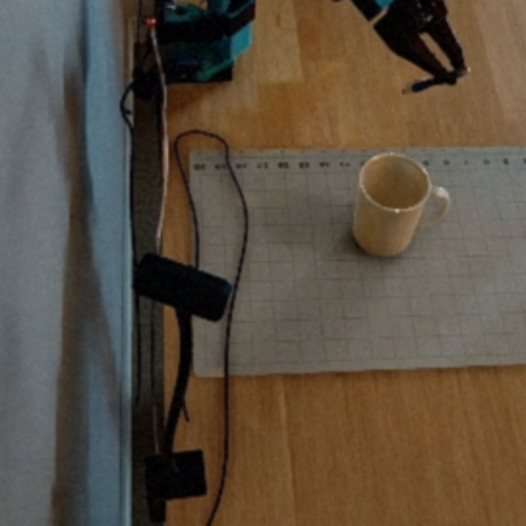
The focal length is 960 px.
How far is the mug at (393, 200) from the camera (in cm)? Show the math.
Actual size ≈ 11.2 cm
Endpoints: (356, 238), (424, 170)
Size in the image = √((424 − 356)² + (238 − 170)²) = 96 px
Depth = focal length × actual size ÷ size in the image = 960 × 11.2 ÷ 96 = 112.0 cm
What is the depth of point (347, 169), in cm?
118.2
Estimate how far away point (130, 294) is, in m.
2.050
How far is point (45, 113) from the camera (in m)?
1.013
